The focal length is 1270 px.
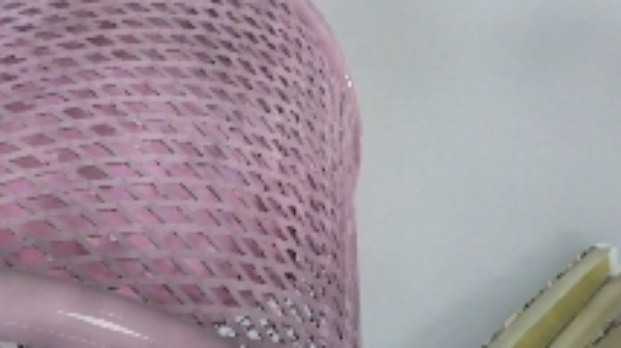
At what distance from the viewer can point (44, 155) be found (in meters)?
0.13

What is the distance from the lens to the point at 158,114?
0.14 metres

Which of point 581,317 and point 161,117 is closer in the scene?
point 161,117

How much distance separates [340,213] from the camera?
0.16 metres

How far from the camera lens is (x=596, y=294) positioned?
571mm

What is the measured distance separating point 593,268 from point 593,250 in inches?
0.74

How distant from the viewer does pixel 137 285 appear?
0.12 metres

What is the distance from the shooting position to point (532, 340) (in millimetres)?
541

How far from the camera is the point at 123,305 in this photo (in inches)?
4.14

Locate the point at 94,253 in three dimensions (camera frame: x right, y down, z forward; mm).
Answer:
(-20, 7, 118)

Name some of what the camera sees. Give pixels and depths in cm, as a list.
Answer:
- pink pen holder (24,172): 12.5 cm

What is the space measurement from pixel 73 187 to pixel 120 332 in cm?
2.5

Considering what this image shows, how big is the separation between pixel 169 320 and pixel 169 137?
1.42 inches

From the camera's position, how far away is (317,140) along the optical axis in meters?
0.17

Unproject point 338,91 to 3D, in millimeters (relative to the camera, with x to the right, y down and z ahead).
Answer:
(4, -12, 192)
